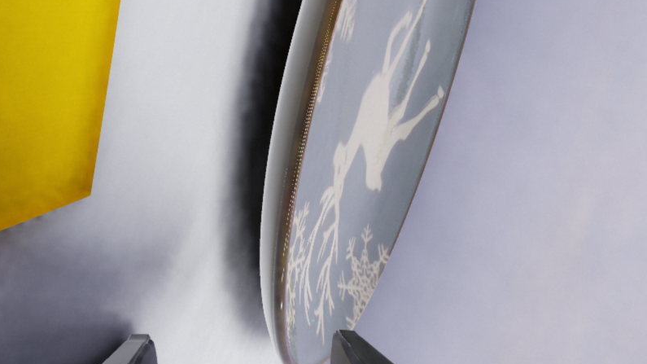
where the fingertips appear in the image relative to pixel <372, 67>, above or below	below
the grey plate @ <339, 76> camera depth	20.6 cm
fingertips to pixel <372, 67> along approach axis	12.4 cm
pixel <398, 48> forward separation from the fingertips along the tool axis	15.2 cm
